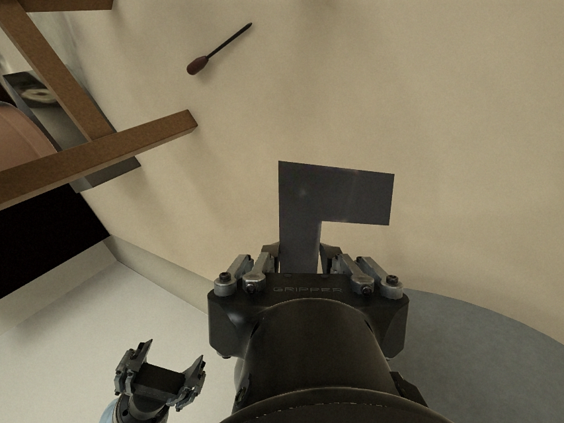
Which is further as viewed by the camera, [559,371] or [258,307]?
[559,371]

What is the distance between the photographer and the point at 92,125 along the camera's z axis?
0.418m

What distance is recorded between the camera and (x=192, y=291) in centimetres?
126.1

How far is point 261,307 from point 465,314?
0.932 ft

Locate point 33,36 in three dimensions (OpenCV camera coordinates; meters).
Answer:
(-0.359, -0.254, 0.393)

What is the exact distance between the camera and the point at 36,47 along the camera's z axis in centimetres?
39.2

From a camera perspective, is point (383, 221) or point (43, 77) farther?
point (43, 77)

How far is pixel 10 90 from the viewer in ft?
2.232

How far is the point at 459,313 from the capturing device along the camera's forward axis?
282mm

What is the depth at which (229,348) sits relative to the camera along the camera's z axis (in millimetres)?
110

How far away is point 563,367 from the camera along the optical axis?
0.762ft

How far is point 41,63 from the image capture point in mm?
393

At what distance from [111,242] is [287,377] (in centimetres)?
211.6

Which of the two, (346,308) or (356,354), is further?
(346,308)

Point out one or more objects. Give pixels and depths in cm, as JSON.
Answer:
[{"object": "wooden stool", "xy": [112, 147], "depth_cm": 42.1}, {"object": "screwdriver", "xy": [198, 65], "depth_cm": 41.4}]

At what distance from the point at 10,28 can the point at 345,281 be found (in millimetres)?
560

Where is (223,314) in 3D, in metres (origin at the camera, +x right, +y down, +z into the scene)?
(-0.024, 0.043, 0.110)
